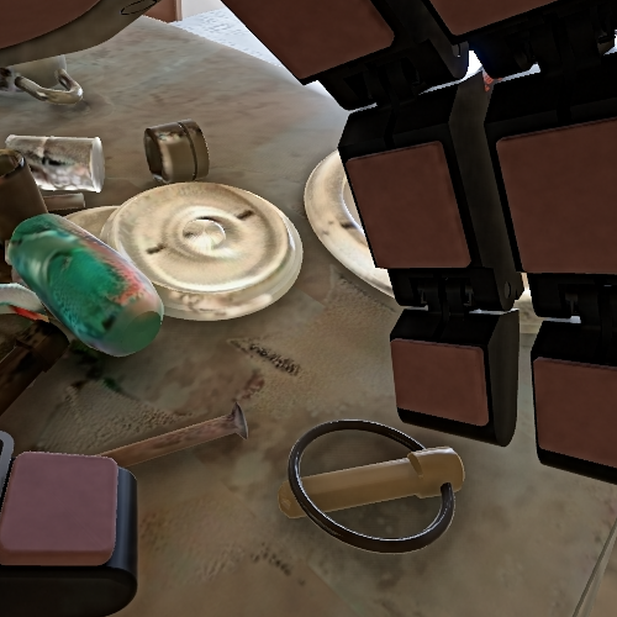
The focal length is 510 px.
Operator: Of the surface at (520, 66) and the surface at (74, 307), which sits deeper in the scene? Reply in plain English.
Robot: The surface at (74, 307) is further away.
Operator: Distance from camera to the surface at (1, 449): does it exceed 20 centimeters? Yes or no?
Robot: no
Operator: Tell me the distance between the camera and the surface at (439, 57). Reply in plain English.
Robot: About 10.0 centimeters from the camera.
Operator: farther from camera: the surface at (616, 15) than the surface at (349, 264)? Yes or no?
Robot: no
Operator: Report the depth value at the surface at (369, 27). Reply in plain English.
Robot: The camera is 8.8 centimeters from the surface at (369, 27).
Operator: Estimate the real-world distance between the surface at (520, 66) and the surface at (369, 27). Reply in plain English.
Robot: Looks like 3.1 centimeters.
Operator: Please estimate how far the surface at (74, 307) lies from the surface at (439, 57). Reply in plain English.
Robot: Close to 13.1 centimeters.
